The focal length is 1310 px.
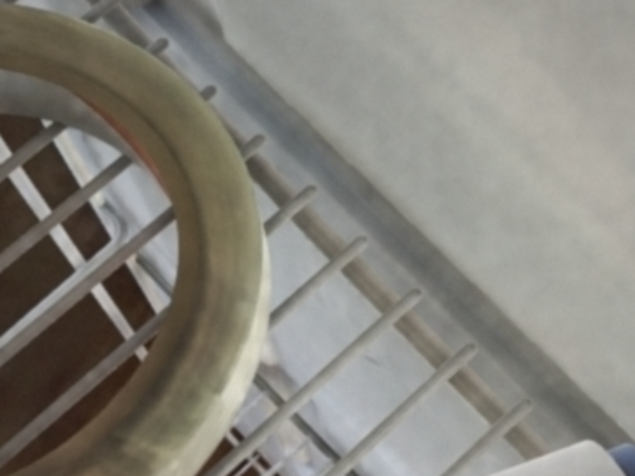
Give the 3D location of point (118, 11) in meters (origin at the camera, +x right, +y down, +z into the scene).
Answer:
(-0.037, -0.042, 0.245)

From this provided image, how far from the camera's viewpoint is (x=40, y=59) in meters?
0.218

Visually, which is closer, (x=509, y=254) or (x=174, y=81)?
(x=509, y=254)

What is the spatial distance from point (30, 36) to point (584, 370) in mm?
105

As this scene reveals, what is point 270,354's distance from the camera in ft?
1.781

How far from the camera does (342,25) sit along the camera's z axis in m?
0.176

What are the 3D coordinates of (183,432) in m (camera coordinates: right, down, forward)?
(-0.020, 0.029, 0.193)

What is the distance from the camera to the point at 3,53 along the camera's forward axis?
21.8cm

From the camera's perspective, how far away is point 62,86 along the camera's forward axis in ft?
0.708

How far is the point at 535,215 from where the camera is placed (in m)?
0.168

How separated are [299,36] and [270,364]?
1.223 feet

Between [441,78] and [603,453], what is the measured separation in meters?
0.062

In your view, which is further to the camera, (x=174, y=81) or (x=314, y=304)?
(x=314, y=304)

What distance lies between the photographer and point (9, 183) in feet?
3.522

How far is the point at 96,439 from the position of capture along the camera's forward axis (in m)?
0.193

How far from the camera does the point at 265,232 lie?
0.736 feet

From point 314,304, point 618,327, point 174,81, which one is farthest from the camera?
point 314,304

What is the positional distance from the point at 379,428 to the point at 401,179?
0.134ft

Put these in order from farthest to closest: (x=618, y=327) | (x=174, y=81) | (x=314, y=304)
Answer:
1. (x=314, y=304)
2. (x=174, y=81)
3. (x=618, y=327)

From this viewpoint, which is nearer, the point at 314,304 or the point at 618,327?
the point at 618,327

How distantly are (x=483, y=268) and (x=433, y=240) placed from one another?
0.046ft

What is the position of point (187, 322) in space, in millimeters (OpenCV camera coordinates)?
(-20, 13, 200)

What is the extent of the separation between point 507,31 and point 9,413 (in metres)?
0.922
